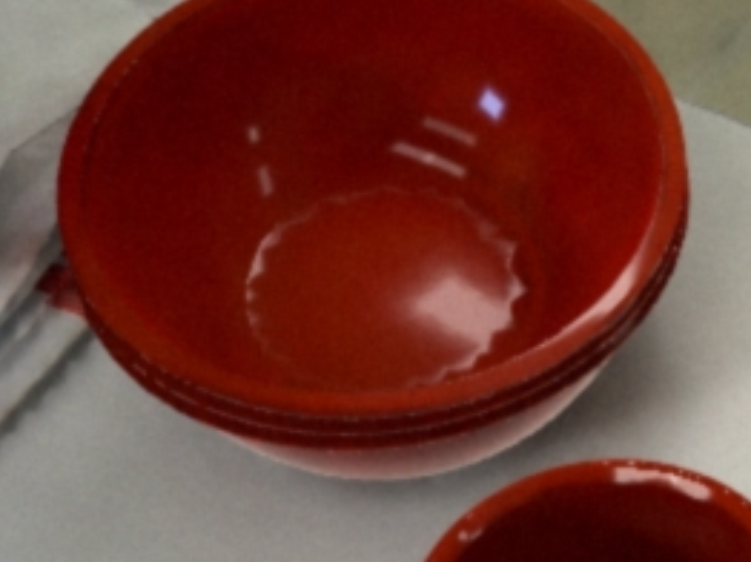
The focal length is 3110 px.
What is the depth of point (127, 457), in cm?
84.1
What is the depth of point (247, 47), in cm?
85.8
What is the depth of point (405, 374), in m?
0.832
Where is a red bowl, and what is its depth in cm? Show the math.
Location: (517, 219)
Edge pixels: (58, 182), (684, 182)
Apparent size = 684 − 58 = 626 px
Actual size ≈ 16.2 cm
Distance from the camera = focal length × actual size ÷ apparent size = 3110 × 16.2 ÷ 626 = 80.5 cm
